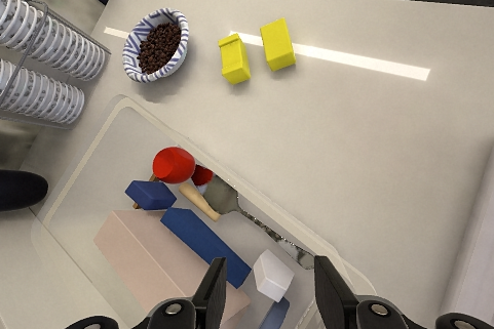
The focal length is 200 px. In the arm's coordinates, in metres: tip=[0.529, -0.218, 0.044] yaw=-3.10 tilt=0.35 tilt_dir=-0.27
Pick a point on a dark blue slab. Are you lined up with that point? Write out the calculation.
Dark blue slab: pixel (185, 219)
Spot straight below the gripper: (304, 230)
Offset right in the picture ≈ -0.161 m
Offset up in the picture ≈ 0.001 m
Picture right, in the arm's axes = (cos(yaw), sin(yaw)) = (cos(-3.10), sin(-3.10)) = (-0.999, -0.042)
Picture up, in the arm's axes = (-sin(yaw), cos(yaw)) = (0.042, -0.999)
Move = offset right × picture right + offset up × picture up = -0.161 × (-0.999, -0.042) + 0.001 × (0.042, -0.999) = (0.161, 0.006) m
Target = tip + move = (0.529, -0.218) + (0.161, 0.006) = (0.690, -0.212) m
Length of the move = √(0.161² + 0.006²) = 0.161 m
Lined up (within 0.02 m)? 0.161 ≥ 0.02, so no
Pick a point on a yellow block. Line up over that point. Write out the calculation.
Yellow block: pixel (276, 58)
Spot straight below the gripper: (304, 230)
Offset right in the picture ≈ -0.031 m
Offset up in the picture ≈ 0.222 m
Picture right, in the arm's axes = (cos(yaw), sin(yaw)) = (cos(-3.10), sin(-3.10)) = (-0.999, -0.042)
Picture up, in the arm's axes = (-sin(yaw), cos(yaw)) = (0.042, -0.999)
Move = offset right × picture right + offset up × picture up = -0.031 × (-0.999, -0.042) + 0.222 × (0.042, -0.999) = (0.040, -0.220) m
Target = tip + move = (0.529, -0.218) + (0.040, -0.220) = (0.569, -0.438) m
Length of the move = √(0.040² + (-0.220)²) = 0.224 m
Already lined up (within 0.02 m)? 0.224 ≥ 0.02, so no
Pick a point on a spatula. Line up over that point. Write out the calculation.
Spatula: pixel (217, 196)
Spot straight below the gripper: (304, 230)
Offset right in the picture ≈ -0.124 m
Offset up in the picture ≈ 0.031 m
Picture right, in the arm's axes = (cos(yaw), sin(yaw)) = (cos(-3.10), sin(-3.10)) = (-0.999, -0.042)
Picture up, in the arm's axes = (-sin(yaw), cos(yaw)) = (0.042, -0.999)
Move = offset right × picture right + offset up × picture up = -0.124 × (-0.999, -0.042) + 0.031 × (0.042, -0.999) = (0.125, -0.026) m
Target = tip + move = (0.529, -0.218) + (0.125, -0.026) = (0.654, -0.244) m
Length of the move = √(0.125² + (-0.026)²) = 0.128 m
Already lined up (within 0.02 m)? 0.128 ≥ 0.02, so no
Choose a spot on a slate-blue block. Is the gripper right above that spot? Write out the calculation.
Slate-blue block: pixel (276, 320)
Spot straight below the gripper: (304, 230)
Offset right in the picture ≈ -0.031 m
Offset up in the picture ≈ -0.085 m
Picture right, in the arm's axes = (cos(yaw), sin(yaw)) = (cos(-3.10), sin(-3.10)) = (-0.999, -0.042)
Picture up, in the arm's axes = (-sin(yaw), cos(yaw)) = (0.042, -0.999)
Move = offset right × picture right + offset up × picture up = -0.031 × (-0.999, -0.042) + (-0.085) × (0.042, -0.999) = (0.027, 0.086) m
Target = tip + move = (0.529, -0.218) + (0.027, 0.086) = (0.556, -0.132) m
Length of the move = √(0.027² + 0.086²) = 0.090 m
Lined up (within 0.02 m)? 0.090 ≥ 0.02, so no
